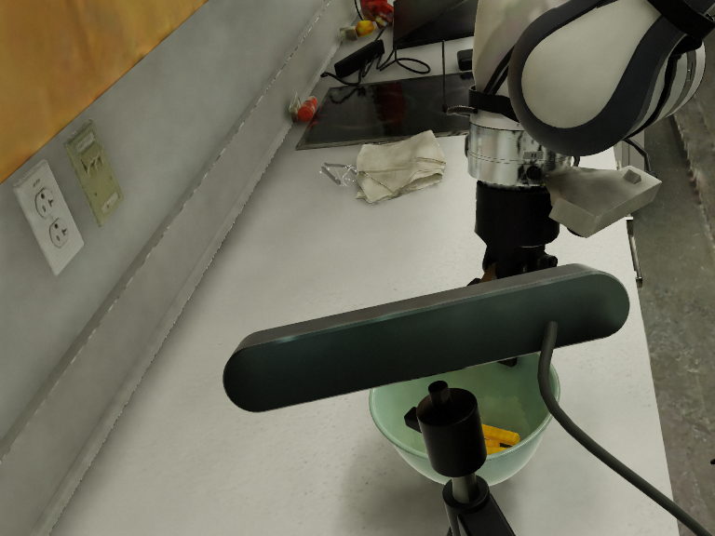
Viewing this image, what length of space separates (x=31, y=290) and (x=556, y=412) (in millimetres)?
681

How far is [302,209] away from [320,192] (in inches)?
2.34

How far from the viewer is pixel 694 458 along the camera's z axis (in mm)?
1831

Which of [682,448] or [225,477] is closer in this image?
[225,477]

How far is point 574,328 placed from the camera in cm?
32.7

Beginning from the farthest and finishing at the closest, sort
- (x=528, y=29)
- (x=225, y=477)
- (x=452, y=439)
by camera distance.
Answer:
(x=225, y=477), (x=528, y=29), (x=452, y=439)

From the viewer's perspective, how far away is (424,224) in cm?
118.8

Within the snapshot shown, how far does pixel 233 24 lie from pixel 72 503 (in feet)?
2.94

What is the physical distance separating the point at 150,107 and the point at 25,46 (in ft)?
2.72

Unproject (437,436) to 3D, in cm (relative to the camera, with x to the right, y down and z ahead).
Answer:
(3.5, 7.4, 34.7)

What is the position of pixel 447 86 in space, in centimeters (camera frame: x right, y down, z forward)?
(18.3, -37.1, 162.1)

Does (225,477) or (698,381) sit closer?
(225,477)

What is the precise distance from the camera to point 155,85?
1132 millimetres

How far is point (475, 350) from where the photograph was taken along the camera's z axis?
327 millimetres

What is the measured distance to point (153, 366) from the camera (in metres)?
1.02

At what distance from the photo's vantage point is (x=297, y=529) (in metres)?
0.76

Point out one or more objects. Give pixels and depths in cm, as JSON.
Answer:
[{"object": "red block", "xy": [380, 15], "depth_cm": 200.4}, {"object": "beige folded cloth", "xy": [411, 165], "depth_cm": 131.5}, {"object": "power brick", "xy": [376, 51], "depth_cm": 184.5}]

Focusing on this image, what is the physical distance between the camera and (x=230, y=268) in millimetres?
1185
